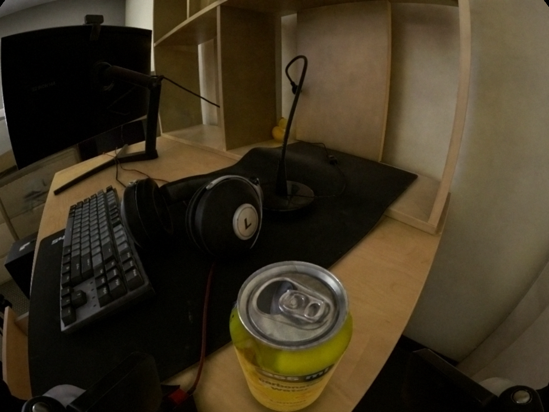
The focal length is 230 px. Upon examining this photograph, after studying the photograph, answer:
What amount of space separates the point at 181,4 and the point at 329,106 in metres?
0.996

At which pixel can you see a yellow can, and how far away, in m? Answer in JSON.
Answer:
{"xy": [277, 320], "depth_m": 0.097}

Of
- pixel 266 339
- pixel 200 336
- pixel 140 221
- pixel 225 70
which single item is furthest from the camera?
pixel 225 70

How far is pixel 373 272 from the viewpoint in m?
0.277

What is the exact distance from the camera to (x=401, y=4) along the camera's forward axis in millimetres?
390

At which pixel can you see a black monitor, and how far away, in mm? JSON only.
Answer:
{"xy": [62, 92], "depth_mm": 448}

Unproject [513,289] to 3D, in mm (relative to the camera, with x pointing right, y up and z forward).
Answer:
(734, -256, 413)

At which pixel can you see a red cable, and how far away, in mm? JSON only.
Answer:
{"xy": [210, 277], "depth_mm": 268}

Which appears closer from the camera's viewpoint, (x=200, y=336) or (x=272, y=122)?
(x=200, y=336)

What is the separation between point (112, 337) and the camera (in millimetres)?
181

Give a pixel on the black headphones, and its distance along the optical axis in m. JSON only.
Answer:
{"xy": [234, 214], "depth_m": 0.266}

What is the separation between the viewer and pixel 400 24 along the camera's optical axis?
42.3cm

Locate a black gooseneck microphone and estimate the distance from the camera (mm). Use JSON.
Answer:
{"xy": [274, 193], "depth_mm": 417}

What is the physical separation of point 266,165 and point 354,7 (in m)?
0.506

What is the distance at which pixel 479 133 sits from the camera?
404mm

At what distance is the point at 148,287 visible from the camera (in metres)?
0.222

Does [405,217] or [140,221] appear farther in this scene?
[405,217]

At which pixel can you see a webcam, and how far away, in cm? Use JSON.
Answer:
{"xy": [96, 22], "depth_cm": 47.1}

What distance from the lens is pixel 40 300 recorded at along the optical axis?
7.74 inches

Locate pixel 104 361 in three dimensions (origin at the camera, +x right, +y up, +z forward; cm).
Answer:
(-17.2, -15.8, 15.5)

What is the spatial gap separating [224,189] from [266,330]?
199 millimetres

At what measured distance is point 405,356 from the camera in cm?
77.2

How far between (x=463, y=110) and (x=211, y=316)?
0.418 metres
